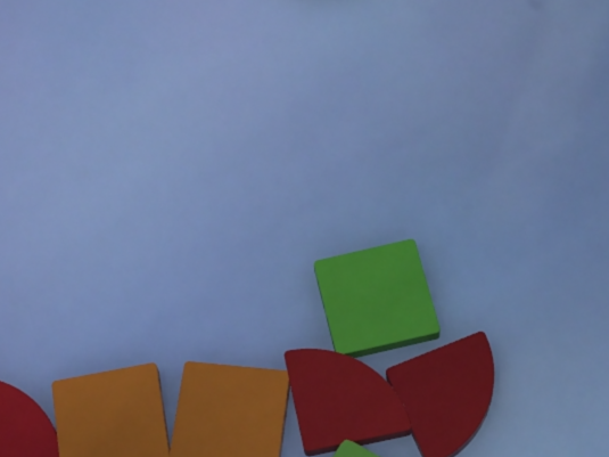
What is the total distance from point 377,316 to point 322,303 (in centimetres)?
1.5

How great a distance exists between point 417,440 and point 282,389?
1.35 inches

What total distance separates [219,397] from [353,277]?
45mm

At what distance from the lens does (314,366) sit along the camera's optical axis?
389 mm

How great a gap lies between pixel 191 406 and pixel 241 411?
0.012m

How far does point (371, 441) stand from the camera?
0.383 m

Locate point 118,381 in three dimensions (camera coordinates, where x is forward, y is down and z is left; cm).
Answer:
(39.0, 3.7, 4.5)

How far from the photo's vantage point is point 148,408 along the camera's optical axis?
15.22 inches

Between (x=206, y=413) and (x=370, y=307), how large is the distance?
0.156 feet

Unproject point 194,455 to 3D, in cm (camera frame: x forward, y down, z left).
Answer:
(38.1, 5.3, 2.6)

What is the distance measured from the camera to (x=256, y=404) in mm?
386

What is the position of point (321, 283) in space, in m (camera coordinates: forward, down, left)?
(0.399, 0.013, -0.004)

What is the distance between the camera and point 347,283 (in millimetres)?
398

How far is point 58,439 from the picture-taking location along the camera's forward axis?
15.14 inches

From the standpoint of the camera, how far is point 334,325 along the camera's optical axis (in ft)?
1.291

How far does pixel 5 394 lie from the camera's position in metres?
0.391

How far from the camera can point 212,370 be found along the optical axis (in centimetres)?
39.0
